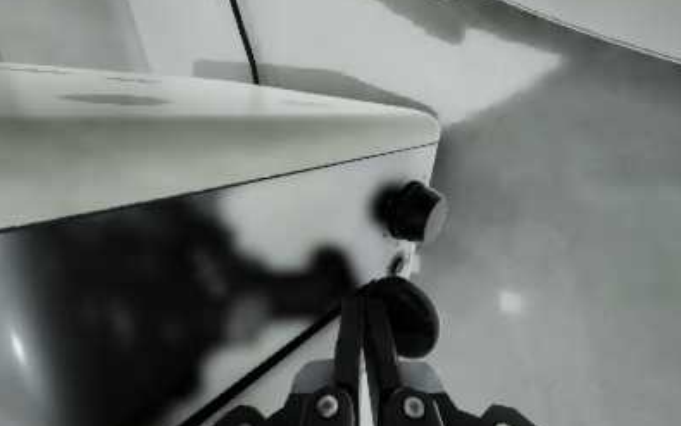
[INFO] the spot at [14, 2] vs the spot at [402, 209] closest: the spot at [402, 209]
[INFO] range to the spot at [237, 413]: 6.7 centimetres
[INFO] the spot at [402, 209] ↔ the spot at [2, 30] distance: 54.8 centimetres
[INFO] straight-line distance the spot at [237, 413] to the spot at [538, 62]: 17.1 centimetres
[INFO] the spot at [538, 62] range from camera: 11.8 centimetres
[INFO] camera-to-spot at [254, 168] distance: 6.2 centimetres
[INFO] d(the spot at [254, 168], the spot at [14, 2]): 55.6 centimetres
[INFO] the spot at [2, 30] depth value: 35.1 centimetres
